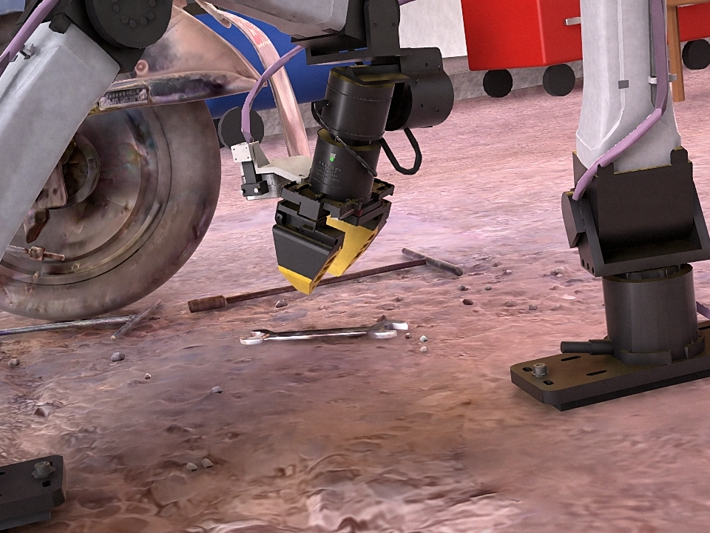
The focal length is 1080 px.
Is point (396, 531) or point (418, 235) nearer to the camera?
point (396, 531)

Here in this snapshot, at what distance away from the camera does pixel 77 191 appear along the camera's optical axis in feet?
3.859

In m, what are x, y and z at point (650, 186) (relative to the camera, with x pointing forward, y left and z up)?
(0.744, -0.201, 0.055)

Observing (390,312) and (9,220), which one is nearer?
(9,220)

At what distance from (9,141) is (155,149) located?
0.527 metres

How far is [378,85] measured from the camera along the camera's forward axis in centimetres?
91.8

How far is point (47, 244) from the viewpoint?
1218mm

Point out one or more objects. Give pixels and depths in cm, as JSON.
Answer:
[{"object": "open-end wrench", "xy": [383, 329], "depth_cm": 98.6}]

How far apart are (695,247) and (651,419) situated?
133 millimetres

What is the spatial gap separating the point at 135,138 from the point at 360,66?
37.3 cm

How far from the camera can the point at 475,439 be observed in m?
0.715

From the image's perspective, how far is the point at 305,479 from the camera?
0.700 metres

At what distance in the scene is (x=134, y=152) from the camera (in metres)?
1.201

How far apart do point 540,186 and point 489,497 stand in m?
1.142

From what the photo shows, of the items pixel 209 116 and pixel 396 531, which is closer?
pixel 396 531

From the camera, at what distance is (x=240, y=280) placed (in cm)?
136.2

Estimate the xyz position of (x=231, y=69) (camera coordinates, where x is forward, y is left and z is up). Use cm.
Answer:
(114.2, 13.1, 20.7)

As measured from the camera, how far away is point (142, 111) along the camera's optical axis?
119.3cm
